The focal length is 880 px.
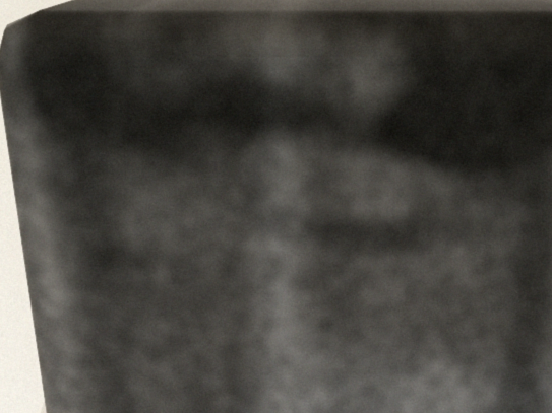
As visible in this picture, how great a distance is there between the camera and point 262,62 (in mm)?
64

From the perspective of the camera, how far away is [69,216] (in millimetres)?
69

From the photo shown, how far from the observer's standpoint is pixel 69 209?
6.8 cm

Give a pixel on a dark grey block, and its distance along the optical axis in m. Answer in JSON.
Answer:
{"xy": [333, 318], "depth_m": 0.069}

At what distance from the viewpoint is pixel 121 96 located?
0.214 ft

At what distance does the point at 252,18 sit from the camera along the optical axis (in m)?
0.064

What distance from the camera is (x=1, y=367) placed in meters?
0.143

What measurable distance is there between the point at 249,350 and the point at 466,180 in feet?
0.072

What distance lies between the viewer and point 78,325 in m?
0.072

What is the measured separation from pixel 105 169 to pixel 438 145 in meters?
0.025

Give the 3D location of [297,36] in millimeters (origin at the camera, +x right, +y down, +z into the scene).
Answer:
(2, -12, 63)

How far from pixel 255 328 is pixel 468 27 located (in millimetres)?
28

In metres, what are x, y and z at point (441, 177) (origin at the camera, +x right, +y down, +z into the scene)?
(0.012, -0.002, 0.065)

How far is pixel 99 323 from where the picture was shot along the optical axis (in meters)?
0.071

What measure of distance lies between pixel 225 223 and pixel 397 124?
1.5cm
